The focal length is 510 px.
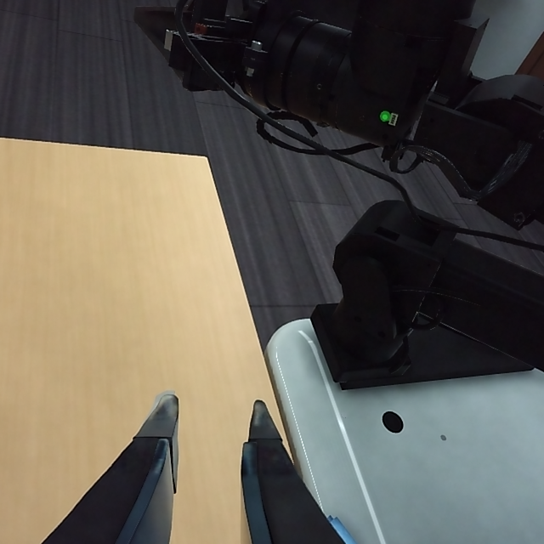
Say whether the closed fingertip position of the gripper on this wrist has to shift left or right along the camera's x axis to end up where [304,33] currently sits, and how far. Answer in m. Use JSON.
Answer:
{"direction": "right", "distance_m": 0.032}

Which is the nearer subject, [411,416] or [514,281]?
[514,281]

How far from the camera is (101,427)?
13.68 inches

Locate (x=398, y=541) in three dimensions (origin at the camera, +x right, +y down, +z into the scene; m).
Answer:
(0.088, 0.188, 0.359)

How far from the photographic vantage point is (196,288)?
1.485ft

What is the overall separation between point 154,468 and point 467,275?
294 millimetres

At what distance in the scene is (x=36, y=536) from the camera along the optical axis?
0.968 ft

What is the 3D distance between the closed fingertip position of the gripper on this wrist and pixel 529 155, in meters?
0.241

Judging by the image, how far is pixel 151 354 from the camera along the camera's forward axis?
39.6cm

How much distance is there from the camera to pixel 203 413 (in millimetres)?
376

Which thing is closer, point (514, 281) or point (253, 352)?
point (514, 281)

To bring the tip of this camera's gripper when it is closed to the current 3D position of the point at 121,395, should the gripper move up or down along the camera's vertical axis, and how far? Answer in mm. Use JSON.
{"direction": "down", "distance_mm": 58}

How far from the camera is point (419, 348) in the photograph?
0.471 meters

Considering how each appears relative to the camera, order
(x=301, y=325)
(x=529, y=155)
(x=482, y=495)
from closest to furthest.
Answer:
(x=529, y=155)
(x=482, y=495)
(x=301, y=325)

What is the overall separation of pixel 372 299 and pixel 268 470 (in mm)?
282

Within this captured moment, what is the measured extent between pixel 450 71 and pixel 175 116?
68.77 inches

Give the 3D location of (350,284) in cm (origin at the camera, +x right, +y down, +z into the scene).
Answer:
(5.5, 0.9, 36.1)

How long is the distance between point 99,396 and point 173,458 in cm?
28.7

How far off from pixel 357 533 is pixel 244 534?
0.316 meters

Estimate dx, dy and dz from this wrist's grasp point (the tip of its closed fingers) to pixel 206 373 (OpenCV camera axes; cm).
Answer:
(-3.9, 4.9, 29.3)

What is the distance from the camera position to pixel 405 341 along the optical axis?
40.1 centimetres

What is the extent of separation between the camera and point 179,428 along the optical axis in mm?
363

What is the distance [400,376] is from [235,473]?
0.555 ft

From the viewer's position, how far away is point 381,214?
369mm

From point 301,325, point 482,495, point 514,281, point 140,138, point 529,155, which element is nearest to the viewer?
point 529,155

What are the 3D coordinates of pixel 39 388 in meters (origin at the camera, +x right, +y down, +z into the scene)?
(-0.159, 0.079, 0.352)

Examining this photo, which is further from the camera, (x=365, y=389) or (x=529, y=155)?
(x=365, y=389)
